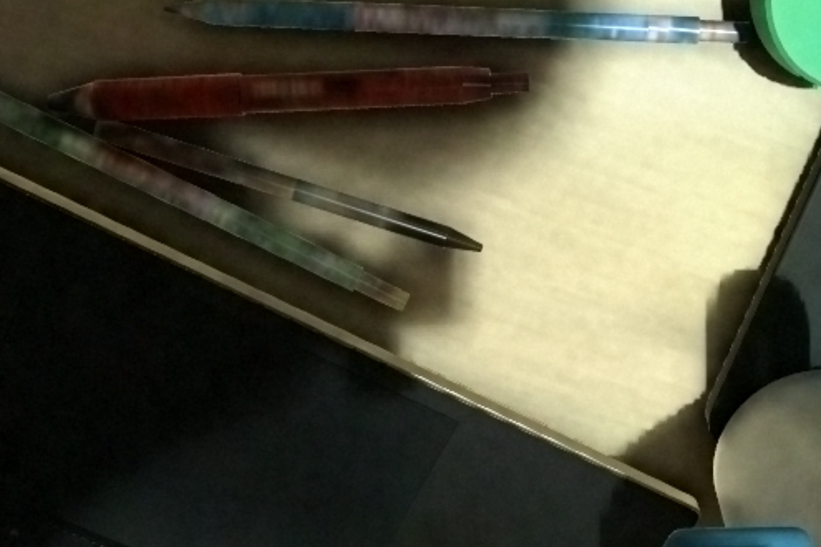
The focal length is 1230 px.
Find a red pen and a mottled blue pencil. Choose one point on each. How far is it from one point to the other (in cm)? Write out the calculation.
Red pen: at (204, 95), depth ~ 38.6 cm
Mottled blue pencil: at (568, 29), depth ~ 38.8 cm
Difference in the image plane ~ 11.6 cm
Depth difference = 38.8 - 38.6 = 0.2 cm
Straight-line distance = sqrt(difference in the image plane**2 + depth difference**2) = sqrt(11.6**2 + 0.2**2) = 11.6 cm
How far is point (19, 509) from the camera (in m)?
0.434
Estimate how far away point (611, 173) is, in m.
0.415
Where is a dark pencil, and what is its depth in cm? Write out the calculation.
Position in the image: (224, 166)
Edge pixels: (94, 126), (482, 248)
Size in pixels = sqrt((482 - 94)**2 + (248 - 126)**2) = 407 px
Actual size ~ 13.1 cm
Distance = focal length * actual size / size in pixels = 1230 * 13.1 / 407 = 39.6 cm
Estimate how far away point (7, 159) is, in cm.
40.3
